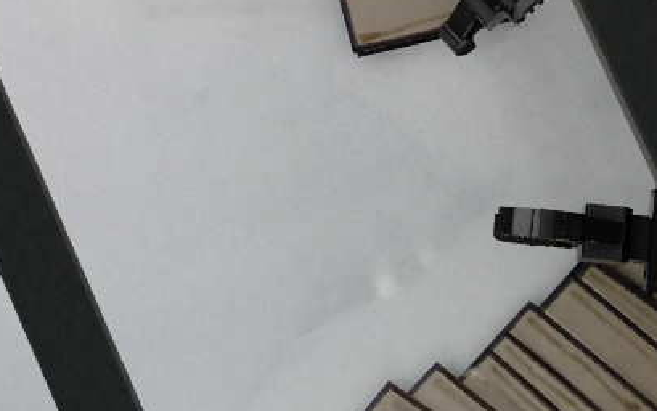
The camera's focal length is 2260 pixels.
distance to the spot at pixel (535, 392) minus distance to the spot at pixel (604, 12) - 1.12 m.
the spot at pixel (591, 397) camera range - 2.36 m.
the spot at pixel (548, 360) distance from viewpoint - 2.36 m.
